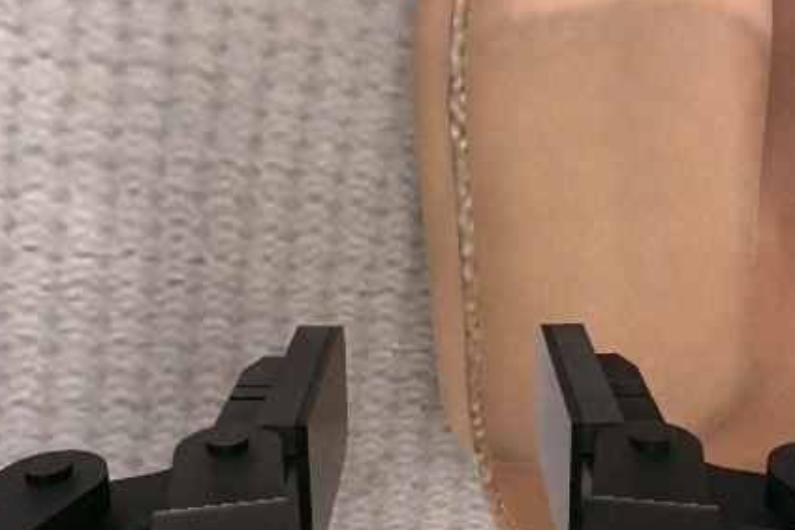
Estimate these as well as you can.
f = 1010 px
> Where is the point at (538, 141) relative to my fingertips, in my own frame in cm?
2.5 to the right, then 1.6 up, then 12.3 forward
